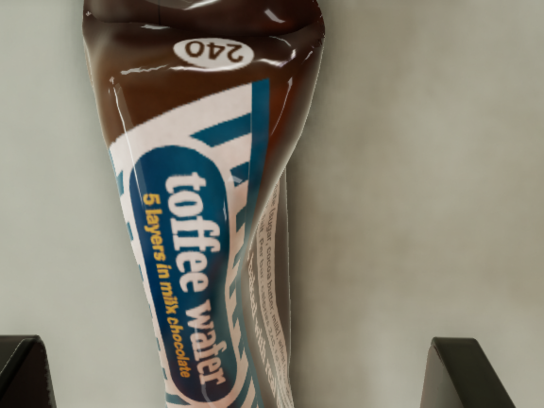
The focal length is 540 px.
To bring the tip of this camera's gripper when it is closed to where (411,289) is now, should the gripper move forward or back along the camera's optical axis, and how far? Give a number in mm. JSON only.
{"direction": "forward", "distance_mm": 23}

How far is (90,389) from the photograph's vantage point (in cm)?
12.8

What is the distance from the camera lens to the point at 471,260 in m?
0.12

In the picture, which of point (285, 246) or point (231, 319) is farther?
point (285, 246)

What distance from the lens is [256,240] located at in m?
0.10

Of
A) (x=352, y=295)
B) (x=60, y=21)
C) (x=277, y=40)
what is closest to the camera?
(x=277, y=40)

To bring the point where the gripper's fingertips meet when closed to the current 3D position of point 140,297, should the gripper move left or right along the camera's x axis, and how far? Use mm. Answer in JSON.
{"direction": "left", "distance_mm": 23}

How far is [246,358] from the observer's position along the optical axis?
94 mm

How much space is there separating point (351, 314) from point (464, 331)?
2.6 cm

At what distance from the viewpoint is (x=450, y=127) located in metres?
0.10

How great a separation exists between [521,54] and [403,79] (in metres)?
0.02

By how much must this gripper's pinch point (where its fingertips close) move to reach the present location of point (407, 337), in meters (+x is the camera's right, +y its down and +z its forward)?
(0.036, 0.003, 0.029)

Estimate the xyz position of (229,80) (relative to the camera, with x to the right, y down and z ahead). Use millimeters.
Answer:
(-6, -16, 72)

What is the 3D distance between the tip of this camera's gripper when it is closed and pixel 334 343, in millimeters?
36

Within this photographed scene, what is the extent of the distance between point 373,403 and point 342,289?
34mm

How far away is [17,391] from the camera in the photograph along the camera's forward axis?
2.98 inches

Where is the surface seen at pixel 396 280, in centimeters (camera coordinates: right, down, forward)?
(2.7, 1.6, 11.7)

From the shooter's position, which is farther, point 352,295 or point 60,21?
point 352,295

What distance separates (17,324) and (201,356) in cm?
5.9

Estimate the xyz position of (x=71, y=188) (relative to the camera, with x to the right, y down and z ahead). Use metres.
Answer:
(-0.040, -0.003, 0.107)

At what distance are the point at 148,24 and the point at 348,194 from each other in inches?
2.04

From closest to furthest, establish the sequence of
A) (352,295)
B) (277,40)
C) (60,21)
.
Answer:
(277,40) → (60,21) → (352,295)

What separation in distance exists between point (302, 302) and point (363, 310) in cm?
1.3

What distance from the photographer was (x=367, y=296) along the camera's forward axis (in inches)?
4.66

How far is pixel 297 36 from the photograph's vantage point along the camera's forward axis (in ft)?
0.24

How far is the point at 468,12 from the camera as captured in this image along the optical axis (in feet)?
0.31
